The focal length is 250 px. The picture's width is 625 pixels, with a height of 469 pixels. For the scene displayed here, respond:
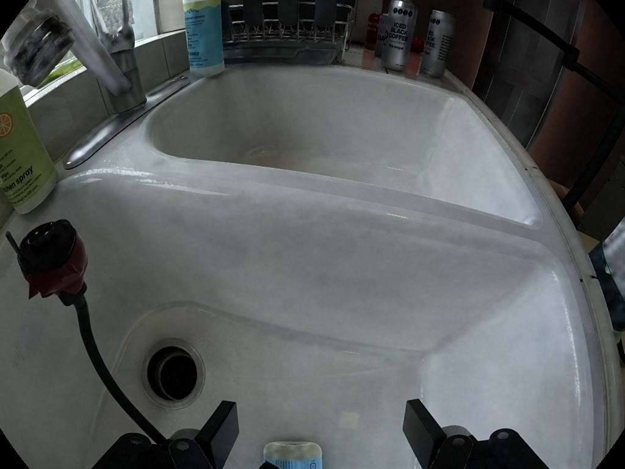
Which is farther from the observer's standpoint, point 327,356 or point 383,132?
point 383,132

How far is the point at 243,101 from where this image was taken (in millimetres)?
440

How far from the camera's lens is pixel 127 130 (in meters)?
0.22

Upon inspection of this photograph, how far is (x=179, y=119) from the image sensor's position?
12.10 inches

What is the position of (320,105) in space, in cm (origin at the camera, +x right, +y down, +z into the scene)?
(1.5, -24.9, 44.5)

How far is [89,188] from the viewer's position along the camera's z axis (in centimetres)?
17.6

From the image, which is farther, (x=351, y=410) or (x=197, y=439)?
(x=351, y=410)

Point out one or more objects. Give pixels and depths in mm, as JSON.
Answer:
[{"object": "faucet", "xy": [135, 100], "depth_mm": 235}, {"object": "dish rack", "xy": [290, 12], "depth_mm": 290}, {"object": "soap bottle", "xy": [201, 50], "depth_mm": 301}, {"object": "silver can", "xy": [434, 51], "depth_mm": 387}]

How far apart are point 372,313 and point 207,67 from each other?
1.420 feet

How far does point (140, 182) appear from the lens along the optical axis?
0.17 meters

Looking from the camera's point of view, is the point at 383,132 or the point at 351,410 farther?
the point at 383,132

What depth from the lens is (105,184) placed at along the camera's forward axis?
0.574ft

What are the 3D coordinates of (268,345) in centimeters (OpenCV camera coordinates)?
(-6.2, 15.6, 33.1)

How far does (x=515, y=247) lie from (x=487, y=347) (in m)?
0.12

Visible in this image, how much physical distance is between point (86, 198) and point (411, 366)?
45.6 centimetres

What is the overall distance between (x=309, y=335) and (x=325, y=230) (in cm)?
22.6

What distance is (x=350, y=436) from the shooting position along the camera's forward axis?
0.25 meters

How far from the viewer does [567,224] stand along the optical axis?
15.6 centimetres
